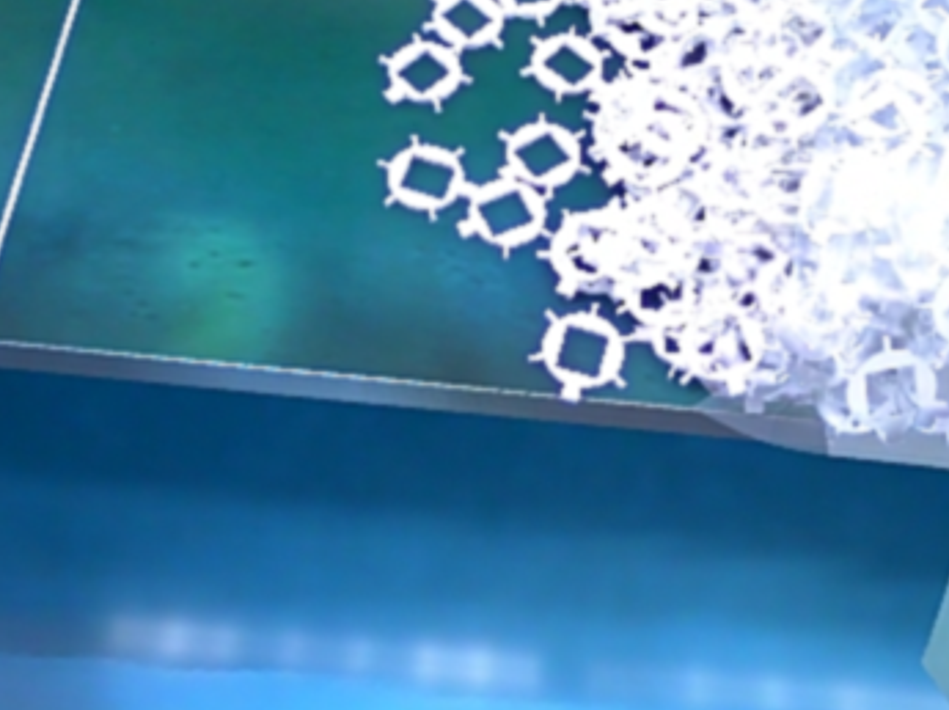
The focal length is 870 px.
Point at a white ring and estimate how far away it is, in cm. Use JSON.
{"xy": [435, 158], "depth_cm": 44.1}
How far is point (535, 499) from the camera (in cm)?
118.4
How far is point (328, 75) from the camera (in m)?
0.462
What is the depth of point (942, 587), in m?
1.163
